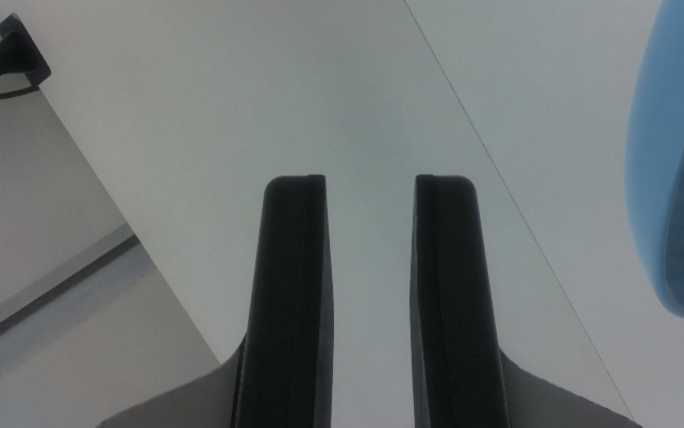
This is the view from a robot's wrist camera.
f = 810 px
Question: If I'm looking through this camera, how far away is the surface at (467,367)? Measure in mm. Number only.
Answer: 66

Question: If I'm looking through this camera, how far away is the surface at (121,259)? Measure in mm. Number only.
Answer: 1031

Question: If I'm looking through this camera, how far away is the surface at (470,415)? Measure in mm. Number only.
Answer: 62

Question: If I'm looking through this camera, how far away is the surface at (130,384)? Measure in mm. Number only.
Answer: 1010

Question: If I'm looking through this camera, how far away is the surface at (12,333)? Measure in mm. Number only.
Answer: 941

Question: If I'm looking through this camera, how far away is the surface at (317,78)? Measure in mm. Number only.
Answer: 632

